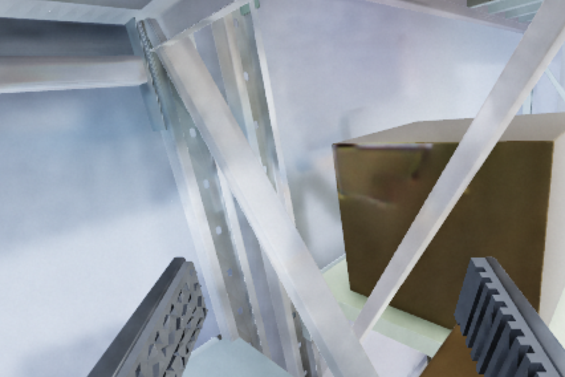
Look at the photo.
Measured at the fingertips, my distance to pixel x=275, y=69 is 0.427 m.
